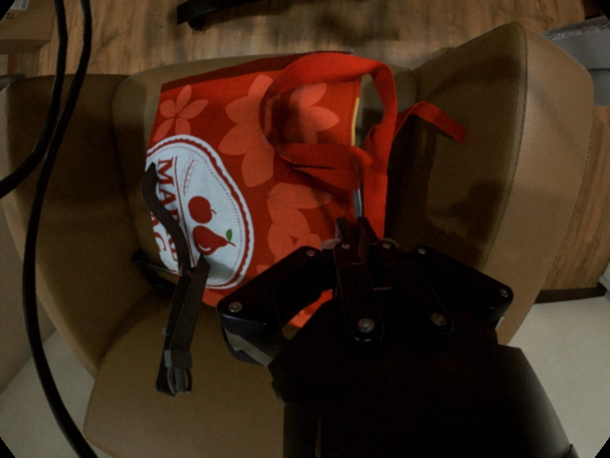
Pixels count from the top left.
point (270, 273)/point (103, 194) closer to camera:
point (270, 273)
measured depth of point (201, 387):
0.363 m
excess range of point (221, 379) relative to point (262, 445):
0.078 m
